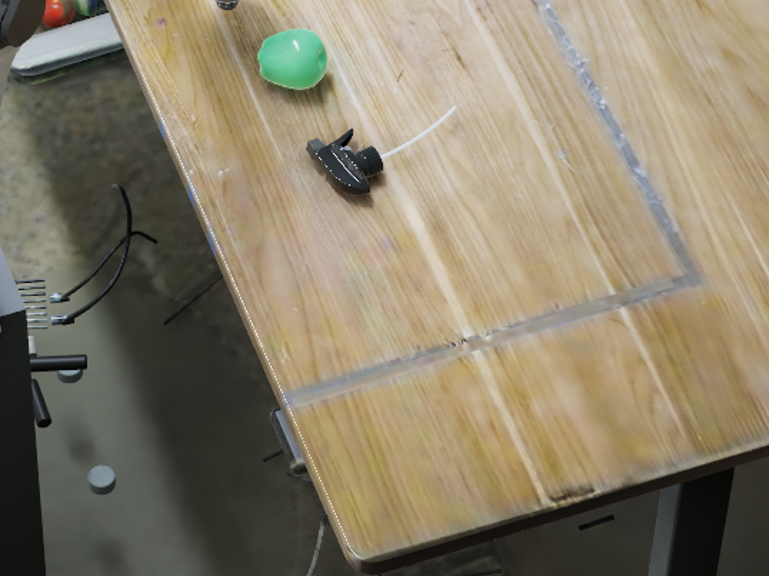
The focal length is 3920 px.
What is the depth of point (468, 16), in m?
4.558
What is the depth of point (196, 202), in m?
4.374
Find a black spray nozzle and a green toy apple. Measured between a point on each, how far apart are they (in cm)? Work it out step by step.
Black spray nozzle: at (348, 169), depth ≈ 437.7 cm
Green toy apple: at (289, 59), depth ≈ 442.6 cm
Difference across the image ≈ 14.2 cm
Depth difference = 442.6 - 437.7 = 4.9 cm
Distance = sqrt(difference across the image^2 + depth difference^2) = sqrt(14.2^2 + 4.9^2) = 15.0 cm
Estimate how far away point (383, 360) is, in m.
4.250
